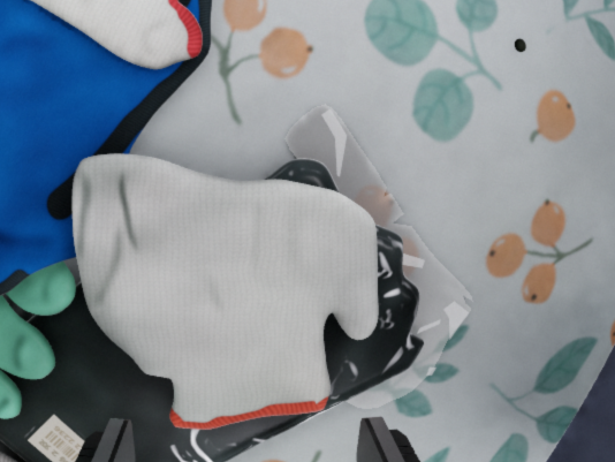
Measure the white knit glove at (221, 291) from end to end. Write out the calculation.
Physical span ≈ 11.5 cm
Opposite edges: (84, 291), (377, 291)
Span in the image = 377 − 84 = 293 px
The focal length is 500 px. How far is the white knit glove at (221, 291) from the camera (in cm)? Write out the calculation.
Depth = focal length × physical span / span in the image = 500 × 11.5 / 293 = 19.6 cm
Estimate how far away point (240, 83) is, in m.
0.20
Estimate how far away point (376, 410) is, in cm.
22.2
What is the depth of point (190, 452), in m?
0.21
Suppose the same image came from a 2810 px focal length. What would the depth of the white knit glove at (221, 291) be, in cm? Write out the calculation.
Depth = focal length × physical span / span in the image = 2810 × 11.5 / 293 = 110.3 cm
